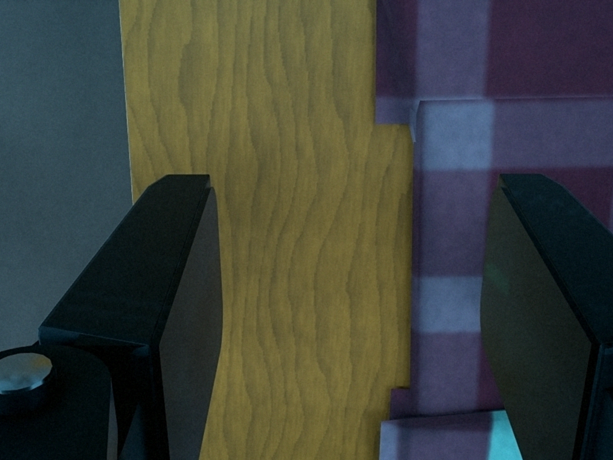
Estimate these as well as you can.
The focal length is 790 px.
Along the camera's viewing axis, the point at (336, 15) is 15.9 cm out.
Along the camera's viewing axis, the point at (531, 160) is 16.5 cm out.
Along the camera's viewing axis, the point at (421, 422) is 18.9 cm out.
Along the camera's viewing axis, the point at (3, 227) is 28.7 cm out.
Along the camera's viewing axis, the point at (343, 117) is 16.7 cm out.
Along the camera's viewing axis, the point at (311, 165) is 17.2 cm out.
